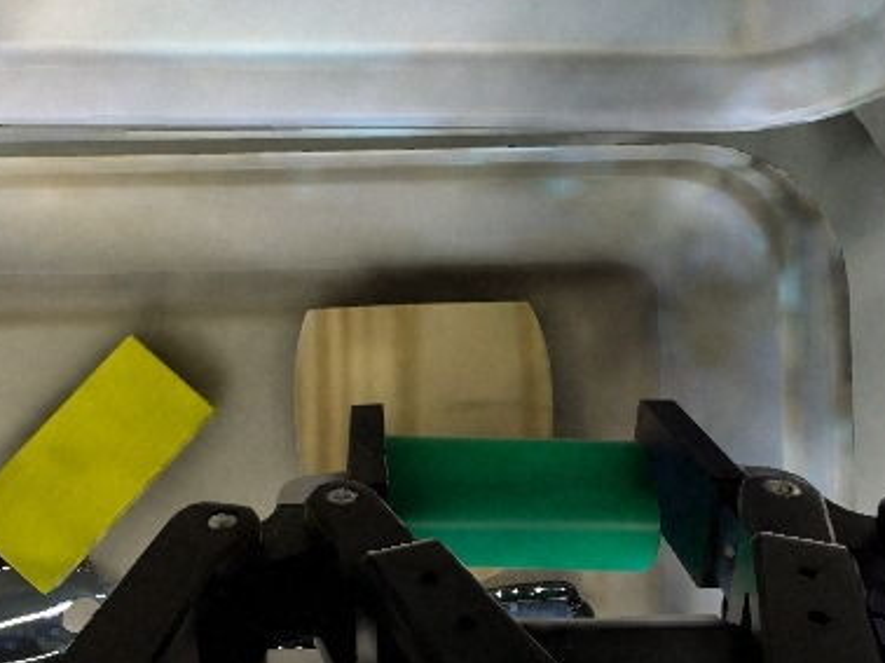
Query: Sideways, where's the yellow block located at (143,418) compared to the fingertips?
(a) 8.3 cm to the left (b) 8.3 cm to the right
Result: a
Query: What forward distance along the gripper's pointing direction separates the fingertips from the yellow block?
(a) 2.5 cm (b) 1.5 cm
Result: b
